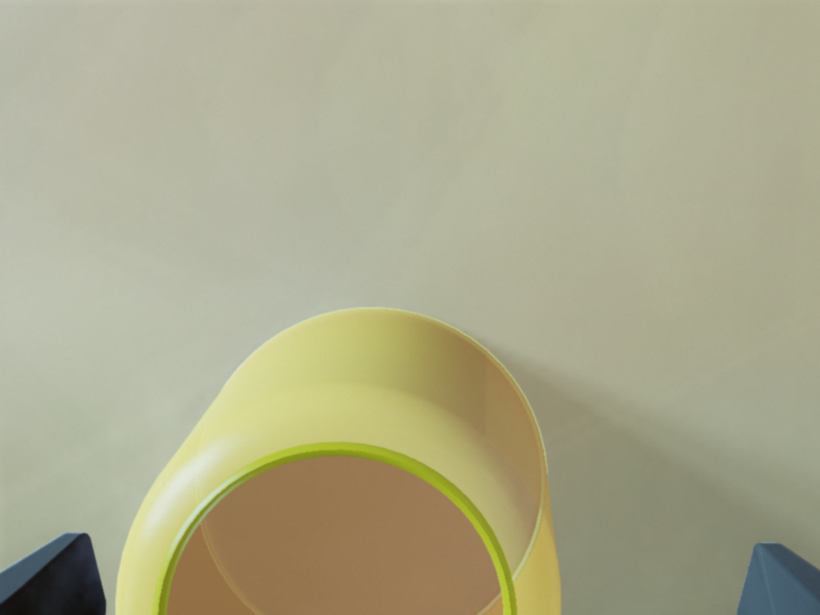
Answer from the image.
Depth-wise, along the approach, pixel [749, 339] lies in front of the fingers by 3.3 inches.
The along-axis distance from the fingertips to pixel [602, 548] works out to 2.4 inches.
The side-to-side move that centers the gripper on pixel [749, 339] is 2.8 inches to the right.
The distance from the camera to pixel [586, 337] comes out to 7.4 inches.
The left/right gap between the gripper fingers and pixel [602, 548] measures 1.5 inches to the right.
